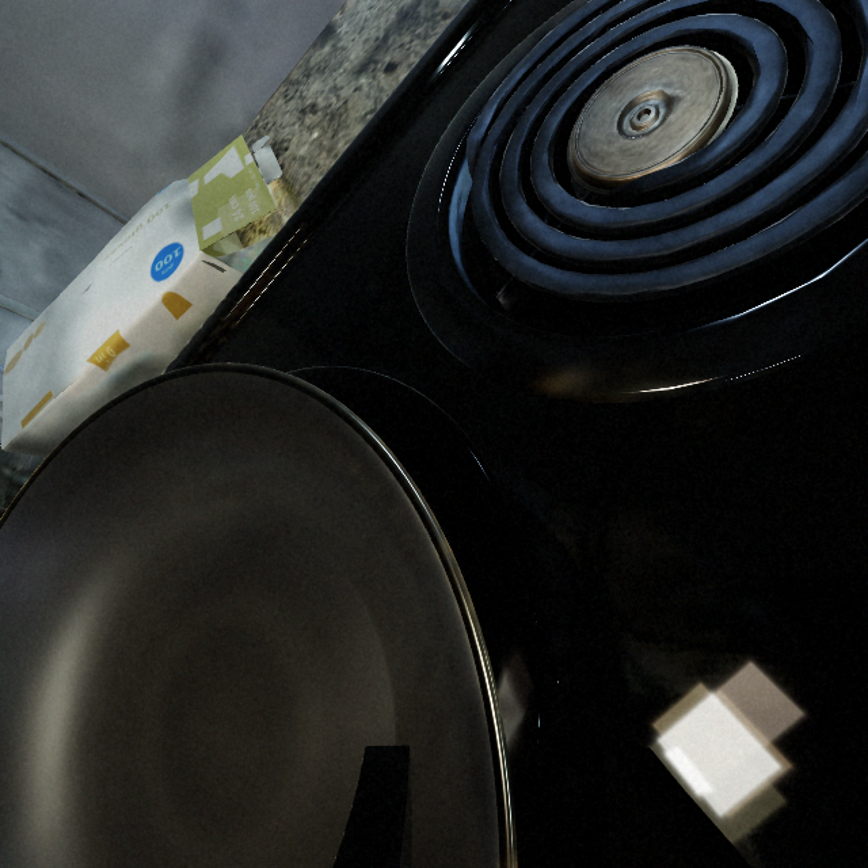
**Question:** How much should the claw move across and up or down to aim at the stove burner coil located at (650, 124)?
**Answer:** 6 cm right, 17 cm up

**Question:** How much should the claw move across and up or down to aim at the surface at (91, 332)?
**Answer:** 26 cm left, 18 cm up

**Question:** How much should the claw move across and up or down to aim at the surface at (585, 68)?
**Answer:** 5 cm right, 21 cm up

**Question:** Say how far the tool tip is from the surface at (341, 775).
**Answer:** Approx. 7 cm

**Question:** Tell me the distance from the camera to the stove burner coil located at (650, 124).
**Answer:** Approx. 16 cm

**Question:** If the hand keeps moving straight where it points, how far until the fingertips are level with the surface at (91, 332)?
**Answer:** Approx. 27 cm

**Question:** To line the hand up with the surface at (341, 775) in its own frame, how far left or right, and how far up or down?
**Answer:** 4 cm left, 2 cm down

